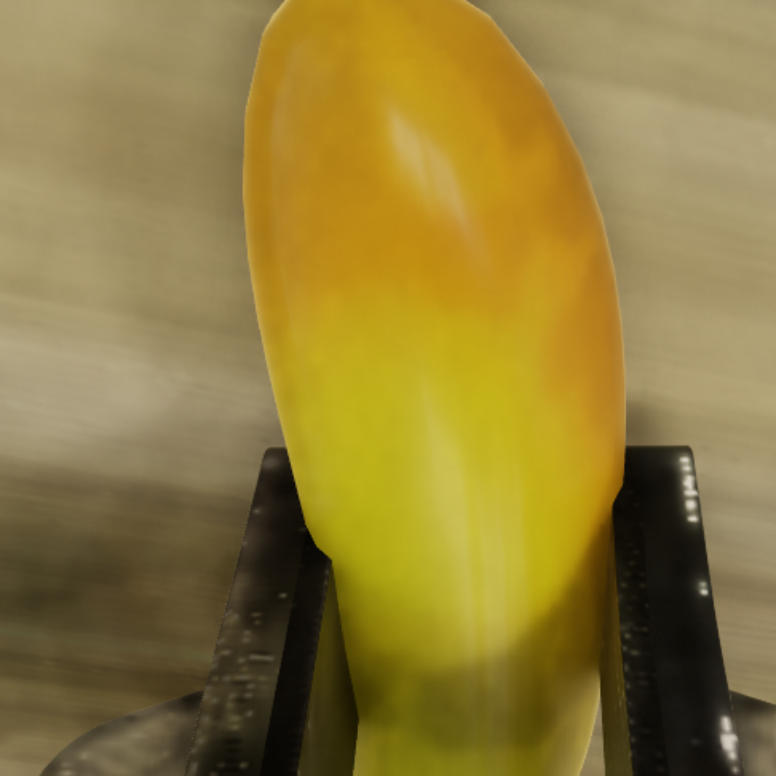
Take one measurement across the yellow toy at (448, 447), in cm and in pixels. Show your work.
True size: about 2.5 cm
Edge pixels: (294, 474), (625, 418)
Size in pixels = sqrt((625 - 294)^2 + (474 - 418)^2) = 336 px
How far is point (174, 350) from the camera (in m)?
0.10
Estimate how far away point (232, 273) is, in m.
0.10
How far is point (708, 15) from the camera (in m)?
0.08
